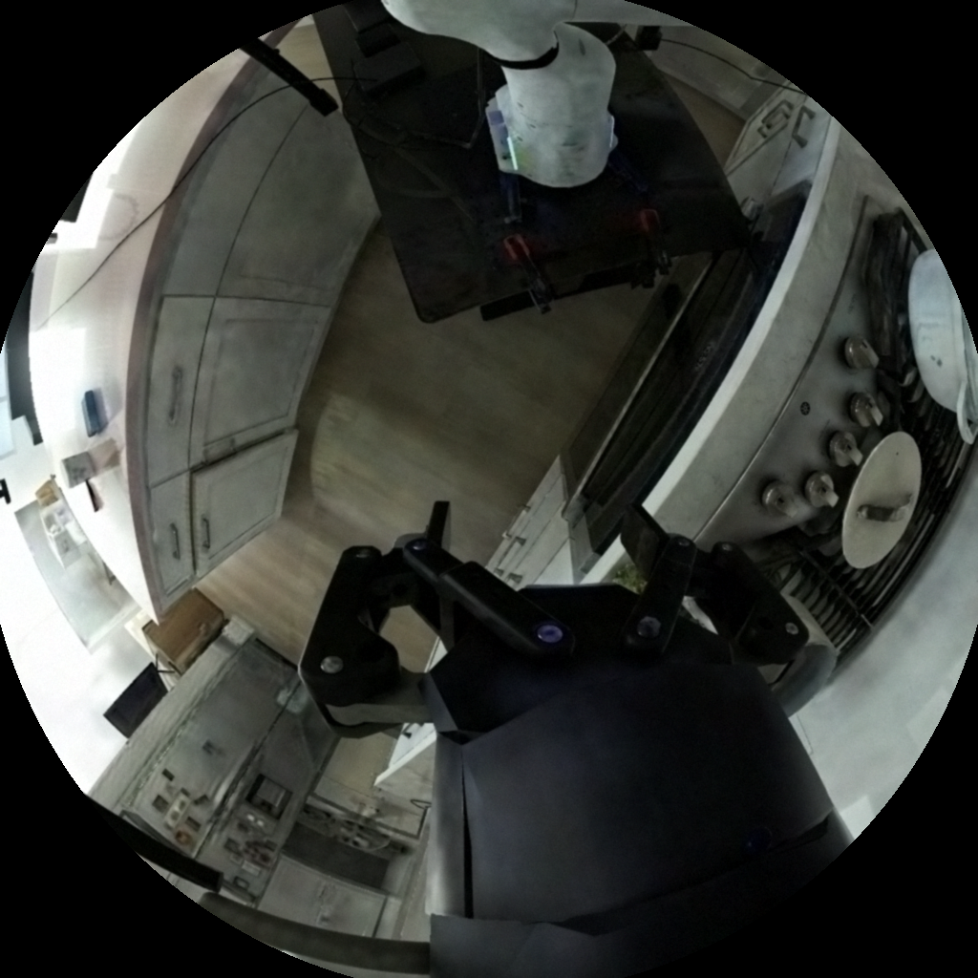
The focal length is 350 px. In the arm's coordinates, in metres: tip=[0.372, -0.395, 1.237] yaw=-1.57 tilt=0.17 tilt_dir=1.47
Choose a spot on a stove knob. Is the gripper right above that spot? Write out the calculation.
Stove knob: pixel (776, 503)
Going straight down, the gripper lands at: (542, 376)
Error right in the picture: about 0.272 m
Error up in the picture: about -0.043 m
Picture right, in the arm's axes = (cos(yaw), sin(yaw)) = (cos(-1.57), sin(-1.57)) = (0.001, -1.000)
Picture up, in the arm's axes = (-sin(yaw), cos(yaw)) = (1.000, 0.001)
Move = error right * picture right + error up * picture up = 0.272 * (0.001, -1.000) + (-0.043) * (1.000, 0.001) = (-0.043, -0.272) m
Goal = tip + move = (0.372, -0.395) + (-0.043, -0.272) = (0.329, -0.667) m
Distance to move = sqrt((-0.043)^2 + (-0.272)^2) = 0.275 m
Lined up (within 0.02 m)? 0.275 >= 0.02, so no
